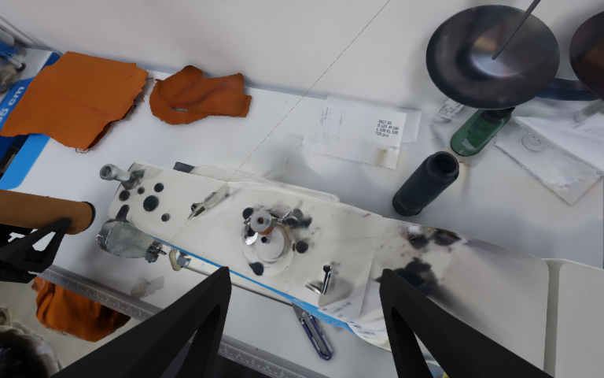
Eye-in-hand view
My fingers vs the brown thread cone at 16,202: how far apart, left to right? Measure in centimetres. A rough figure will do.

Left: 39 cm.

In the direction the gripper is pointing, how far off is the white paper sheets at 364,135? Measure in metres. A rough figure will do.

0.40 m.

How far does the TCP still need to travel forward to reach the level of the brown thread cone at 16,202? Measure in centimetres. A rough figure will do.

20 cm.

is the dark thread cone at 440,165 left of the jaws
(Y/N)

N.

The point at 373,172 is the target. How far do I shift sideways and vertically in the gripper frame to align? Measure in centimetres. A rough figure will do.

Right: 13 cm, then down: 8 cm.

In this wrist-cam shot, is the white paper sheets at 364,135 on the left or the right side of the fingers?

Right.

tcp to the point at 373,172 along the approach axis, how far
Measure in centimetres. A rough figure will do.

35 cm.

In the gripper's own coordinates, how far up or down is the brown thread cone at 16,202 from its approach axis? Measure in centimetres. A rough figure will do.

Down: 7 cm.

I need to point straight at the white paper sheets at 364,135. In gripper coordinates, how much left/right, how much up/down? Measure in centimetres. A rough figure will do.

Right: 12 cm, then down: 3 cm.

